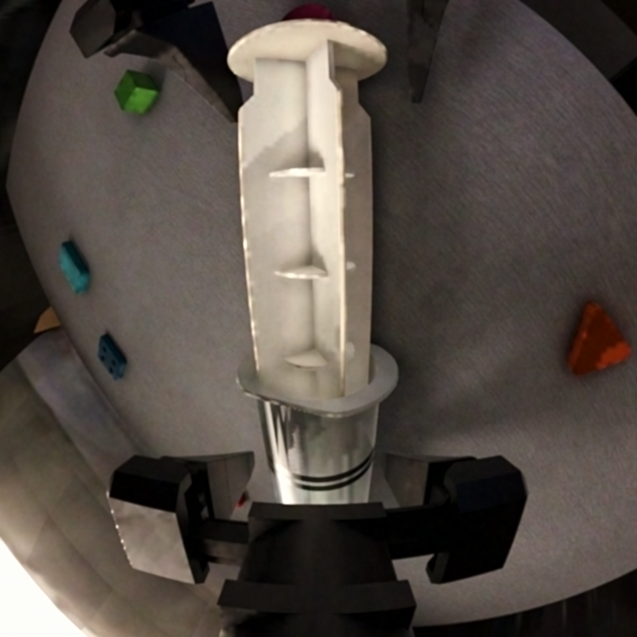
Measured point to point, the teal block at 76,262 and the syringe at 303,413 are 13.5 inches apart.
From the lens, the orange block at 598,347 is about 4.6 inches away.
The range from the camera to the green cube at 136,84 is 6.4 inches.
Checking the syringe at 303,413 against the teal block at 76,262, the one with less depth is the syringe.
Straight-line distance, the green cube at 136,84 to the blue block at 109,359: 11.8 inches.
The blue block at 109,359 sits 12.5 inches from the camera.
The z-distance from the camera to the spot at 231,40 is 5.9 inches.
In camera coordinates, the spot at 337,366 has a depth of 5.3 inches.
